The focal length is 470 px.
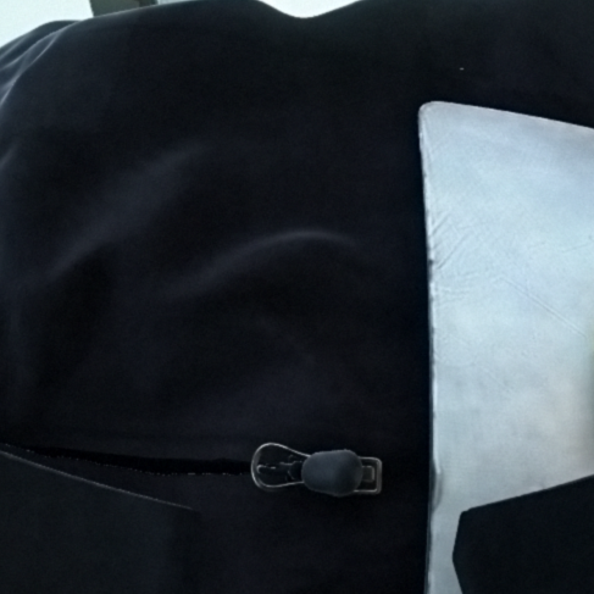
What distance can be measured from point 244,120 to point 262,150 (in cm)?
1.8

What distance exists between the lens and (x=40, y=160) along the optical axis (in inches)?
6.00

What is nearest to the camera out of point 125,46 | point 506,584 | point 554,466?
point 506,584

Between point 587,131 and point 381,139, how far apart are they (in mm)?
91

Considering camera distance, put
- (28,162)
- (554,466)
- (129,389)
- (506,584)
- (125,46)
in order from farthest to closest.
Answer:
1. (125,46)
2. (28,162)
3. (129,389)
4. (554,466)
5. (506,584)

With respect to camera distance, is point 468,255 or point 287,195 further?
point 287,195

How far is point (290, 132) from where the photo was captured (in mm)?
165

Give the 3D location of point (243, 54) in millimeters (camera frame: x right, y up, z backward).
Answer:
(-22, 94, -167)

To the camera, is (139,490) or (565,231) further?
(565,231)

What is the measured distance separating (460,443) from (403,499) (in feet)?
0.060

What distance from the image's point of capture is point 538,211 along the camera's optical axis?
0.447ft

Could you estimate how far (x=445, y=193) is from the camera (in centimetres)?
14.1

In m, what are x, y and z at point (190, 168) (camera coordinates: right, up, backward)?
(-0.035, 0.042, -0.148)

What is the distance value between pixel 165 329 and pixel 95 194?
0.209ft

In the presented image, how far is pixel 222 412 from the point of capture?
0.382ft

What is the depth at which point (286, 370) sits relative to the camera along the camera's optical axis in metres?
0.117

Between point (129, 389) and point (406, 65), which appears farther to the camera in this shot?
point (406, 65)

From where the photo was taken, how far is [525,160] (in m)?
0.151

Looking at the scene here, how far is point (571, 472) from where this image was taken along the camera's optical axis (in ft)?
0.297

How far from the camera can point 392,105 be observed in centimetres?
17.5

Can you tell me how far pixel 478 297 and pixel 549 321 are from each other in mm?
21

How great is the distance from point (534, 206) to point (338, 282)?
71mm

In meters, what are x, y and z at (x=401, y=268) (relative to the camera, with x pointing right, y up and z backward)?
(0.031, 0.008, -0.136)
